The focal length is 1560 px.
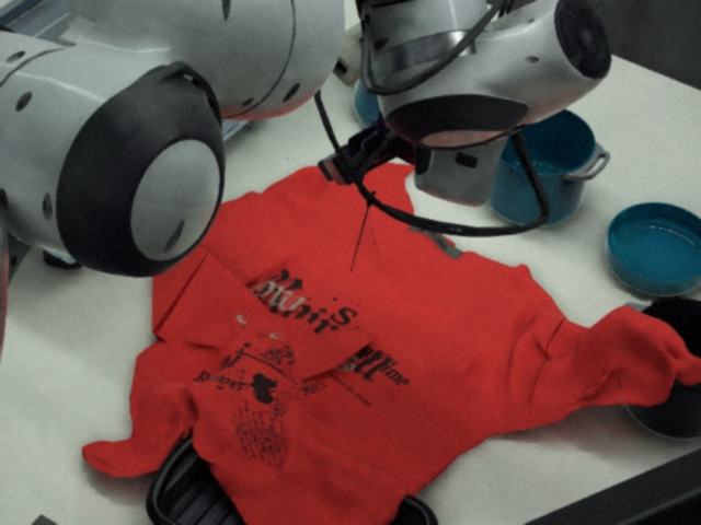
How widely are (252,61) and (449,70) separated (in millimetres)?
256

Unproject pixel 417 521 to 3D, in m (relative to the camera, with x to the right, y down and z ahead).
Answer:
(0.060, 0.230, 1.383)

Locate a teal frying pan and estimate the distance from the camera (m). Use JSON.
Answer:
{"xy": [671, 232], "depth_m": 1.665}

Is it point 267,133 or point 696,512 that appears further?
point 267,133

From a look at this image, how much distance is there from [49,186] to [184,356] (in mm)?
719

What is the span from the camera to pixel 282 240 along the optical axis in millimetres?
1633

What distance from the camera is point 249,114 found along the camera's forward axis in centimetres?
97.1

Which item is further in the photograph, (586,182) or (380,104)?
(586,182)

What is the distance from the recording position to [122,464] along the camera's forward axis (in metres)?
1.413

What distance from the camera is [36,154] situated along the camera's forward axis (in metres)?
0.818

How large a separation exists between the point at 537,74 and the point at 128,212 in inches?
17.80

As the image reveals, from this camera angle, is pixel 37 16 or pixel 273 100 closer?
pixel 273 100

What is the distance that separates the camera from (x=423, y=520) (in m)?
1.373

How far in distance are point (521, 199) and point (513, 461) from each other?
12.22 inches

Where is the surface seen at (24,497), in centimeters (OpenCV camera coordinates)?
(-29.6, 21.3, 141.4)

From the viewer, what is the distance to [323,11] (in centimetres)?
97.3

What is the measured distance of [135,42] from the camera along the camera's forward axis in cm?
87.1

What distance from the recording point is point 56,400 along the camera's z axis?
4.892ft
